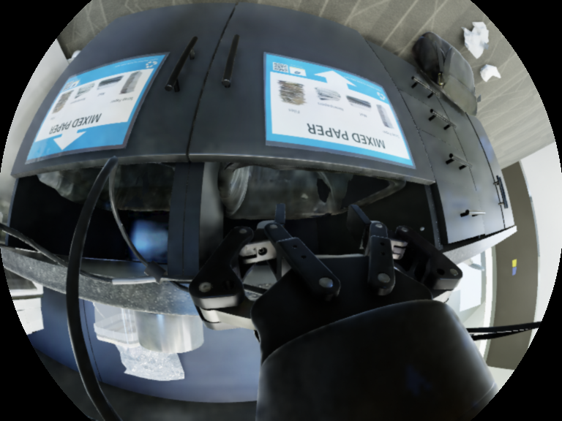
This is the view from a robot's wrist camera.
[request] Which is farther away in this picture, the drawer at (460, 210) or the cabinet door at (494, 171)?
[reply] cabinet door
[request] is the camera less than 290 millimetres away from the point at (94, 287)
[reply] Yes.
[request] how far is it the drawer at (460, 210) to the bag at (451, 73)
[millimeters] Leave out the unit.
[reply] 616
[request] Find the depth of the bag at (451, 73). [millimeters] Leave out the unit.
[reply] 429
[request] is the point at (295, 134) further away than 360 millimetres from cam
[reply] No.
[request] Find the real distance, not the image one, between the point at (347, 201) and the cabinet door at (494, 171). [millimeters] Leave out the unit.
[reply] 909
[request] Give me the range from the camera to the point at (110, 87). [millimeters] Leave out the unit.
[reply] 198
